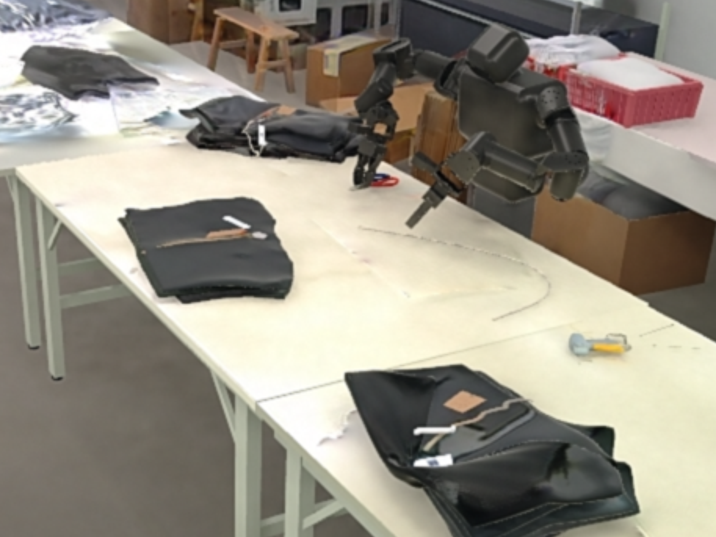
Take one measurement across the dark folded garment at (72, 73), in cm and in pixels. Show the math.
Actual size ≈ 60.6 cm
Opposite edges: (23, 67), (157, 84)
Size in pixels = √((157 - 23)² + (84 - 67)²) = 135 px
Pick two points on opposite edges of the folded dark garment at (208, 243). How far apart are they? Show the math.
Actual size ≈ 39.8 cm
Opposite edges: (141, 245), (280, 242)
Size in pixels = √((280 - 141)² + (245 - 242)²) = 139 px
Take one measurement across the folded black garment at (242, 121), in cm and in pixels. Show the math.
Actual size ≈ 61.5 cm
Opposite edges: (178, 110), (340, 139)
Size in pixels = √((340 - 178)² + (139 - 110)²) = 165 px
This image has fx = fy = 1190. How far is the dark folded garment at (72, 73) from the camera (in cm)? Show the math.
Depth = focal length · actual size / size in pixels = 1190 · 60.6 / 135 = 534.2 cm
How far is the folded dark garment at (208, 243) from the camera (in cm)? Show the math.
Depth = focal length · actual size / size in pixels = 1190 · 39.8 / 139 = 340.7 cm
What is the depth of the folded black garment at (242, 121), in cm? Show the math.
Depth = focal length · actual size / size in pixels = 1190 · 61.5 / 165 = 443.5 cm
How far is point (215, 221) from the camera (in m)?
3.552
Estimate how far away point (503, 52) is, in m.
3.524
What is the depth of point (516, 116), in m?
3.556
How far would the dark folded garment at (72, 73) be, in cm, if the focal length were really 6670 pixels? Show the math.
Depth = focal length · actual size / size in pixels = 6670 · 60.6 / 135 = 2994.1 cm
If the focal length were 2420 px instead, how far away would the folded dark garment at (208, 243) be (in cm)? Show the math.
Depth = focal length · actual size / size in pixels = 2420 · 39.8 / 139 = 692.9 cm
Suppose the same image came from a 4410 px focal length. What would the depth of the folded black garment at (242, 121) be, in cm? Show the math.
Depth = focal length · actual size / size in pixels = 4410 · 61.5 / 165 = 1643.7 cm
